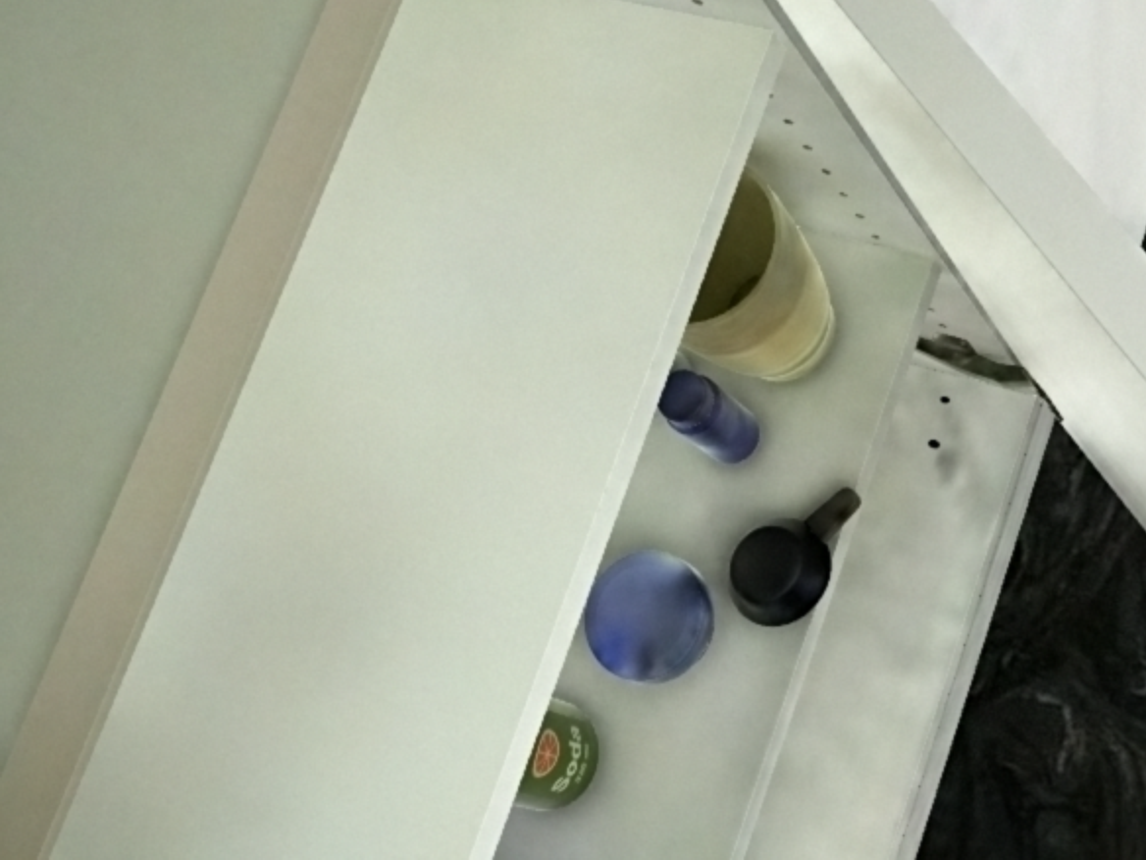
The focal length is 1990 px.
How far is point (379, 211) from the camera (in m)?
0.878
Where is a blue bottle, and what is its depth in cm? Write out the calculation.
Position in the image: (736, 429)
Endpoints: (700, 447), (737, 401)
Span in the image = sqrt((737 - 700)^2 + (447 - 401)^2) = 59 px
True span ≈ 3.2 cm
Distance = focal length * true span / span in the image = 1990 * 3.2 / 59 = 107.9 cm
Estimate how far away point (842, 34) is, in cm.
58.0
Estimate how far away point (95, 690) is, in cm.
51.3
